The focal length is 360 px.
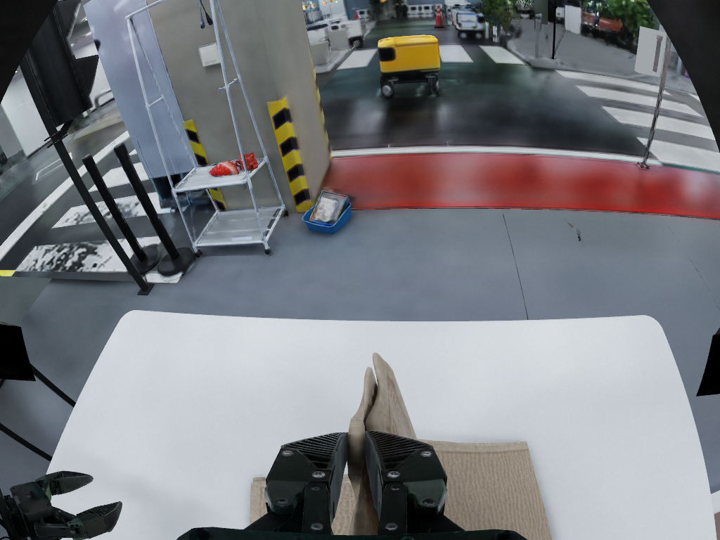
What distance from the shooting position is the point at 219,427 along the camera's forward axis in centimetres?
52.7

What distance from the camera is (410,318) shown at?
1.634m

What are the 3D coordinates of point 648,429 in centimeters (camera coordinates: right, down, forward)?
(45.9, 25.3, 40.4)

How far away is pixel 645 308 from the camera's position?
1.421m

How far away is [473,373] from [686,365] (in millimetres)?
1485

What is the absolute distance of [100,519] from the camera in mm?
286

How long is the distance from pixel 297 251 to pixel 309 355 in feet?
5.045

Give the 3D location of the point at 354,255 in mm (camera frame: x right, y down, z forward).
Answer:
(-29, -80, 2004)

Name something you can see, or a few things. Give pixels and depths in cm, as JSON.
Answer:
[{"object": "blue bin", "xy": [333, 227], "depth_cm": 212.4}, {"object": "rack", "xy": [259, 221], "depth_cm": 198.4}]

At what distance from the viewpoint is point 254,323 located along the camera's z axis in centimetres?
68.4

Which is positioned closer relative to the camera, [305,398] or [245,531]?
[245,531]

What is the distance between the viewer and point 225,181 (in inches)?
75.59

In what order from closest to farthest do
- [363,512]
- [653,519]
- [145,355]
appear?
[363,512], [653,519], [145,355]

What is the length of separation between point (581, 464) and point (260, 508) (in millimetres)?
460

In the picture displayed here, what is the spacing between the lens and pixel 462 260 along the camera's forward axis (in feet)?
6.100

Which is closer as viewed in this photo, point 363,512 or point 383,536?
point 383,536

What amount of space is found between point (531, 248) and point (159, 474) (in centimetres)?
194.5

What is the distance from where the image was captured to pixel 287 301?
1.818 metres
